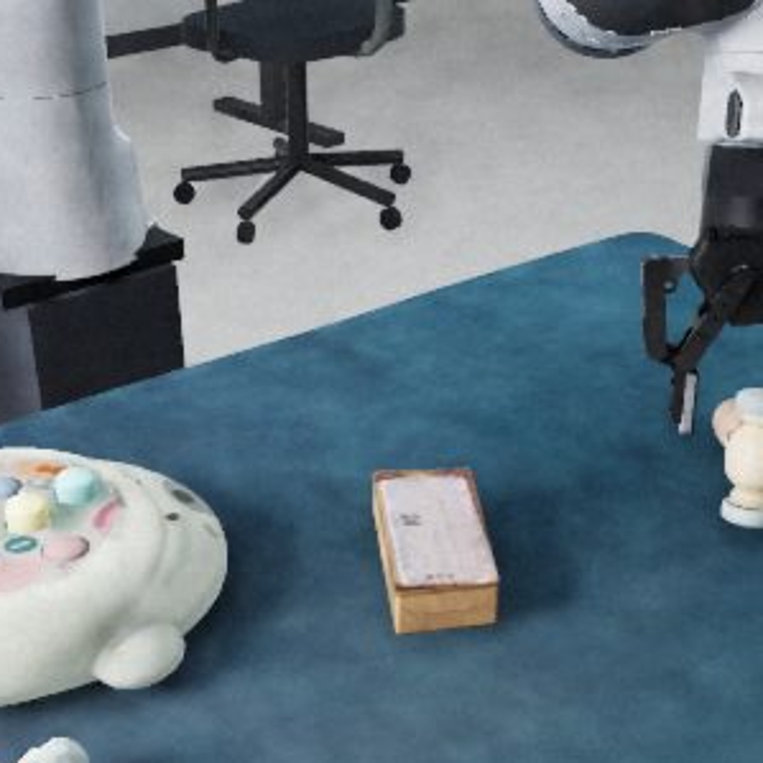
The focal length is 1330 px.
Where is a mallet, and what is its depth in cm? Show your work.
Pixel: (759, 470)
Endpoints: (746, 527), (758, 388)
Size in the image = sqrt((758 - 746)^2 + (527 - 388)^2) = 140 px
Physical size ≈ 7.6 cm
Depth = focal length * physical size / size in the image = 1330 * 7.6 / 140 = 72.2 cm
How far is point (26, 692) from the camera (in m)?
0.616
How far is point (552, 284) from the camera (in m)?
1.053
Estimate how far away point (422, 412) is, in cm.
87.2
